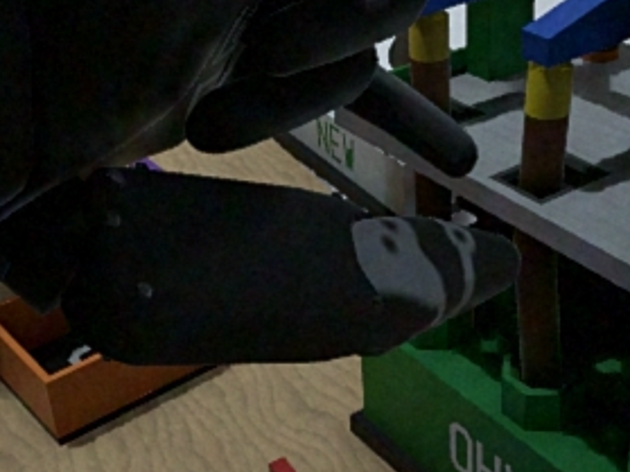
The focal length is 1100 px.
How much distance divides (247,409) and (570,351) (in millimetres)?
145

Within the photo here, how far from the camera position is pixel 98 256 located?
0.164 meters

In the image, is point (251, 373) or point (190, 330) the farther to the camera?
point (251, 373)

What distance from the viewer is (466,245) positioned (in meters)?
0.218

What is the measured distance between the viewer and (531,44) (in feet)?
0.894

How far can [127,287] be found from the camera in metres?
0.164

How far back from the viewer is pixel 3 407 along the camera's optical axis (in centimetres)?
44.5

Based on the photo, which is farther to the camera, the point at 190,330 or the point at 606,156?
the point at 606,156

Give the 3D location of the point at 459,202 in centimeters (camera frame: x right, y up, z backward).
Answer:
(4.9, 1.1, -37.0)

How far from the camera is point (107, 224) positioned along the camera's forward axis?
0.548 ft

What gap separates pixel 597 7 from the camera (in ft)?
0.891

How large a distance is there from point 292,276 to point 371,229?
0.026 metres

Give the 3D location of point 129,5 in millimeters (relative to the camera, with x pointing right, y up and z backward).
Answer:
(-24, 30, -143)

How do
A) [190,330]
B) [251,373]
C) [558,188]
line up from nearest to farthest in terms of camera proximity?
[190,330] < [558,188] < [251,373]

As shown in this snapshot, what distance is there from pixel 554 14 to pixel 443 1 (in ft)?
0.150

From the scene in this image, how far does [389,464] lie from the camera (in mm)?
394

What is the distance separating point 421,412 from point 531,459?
0.056m

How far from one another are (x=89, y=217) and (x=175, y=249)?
0.013 m

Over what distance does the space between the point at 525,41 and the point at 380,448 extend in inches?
6.98

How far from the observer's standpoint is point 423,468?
381mm

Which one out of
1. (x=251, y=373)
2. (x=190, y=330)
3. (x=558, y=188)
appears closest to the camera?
(x=190, y=330)

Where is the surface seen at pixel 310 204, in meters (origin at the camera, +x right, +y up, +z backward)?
(-0.001, 0.006, -0.195)
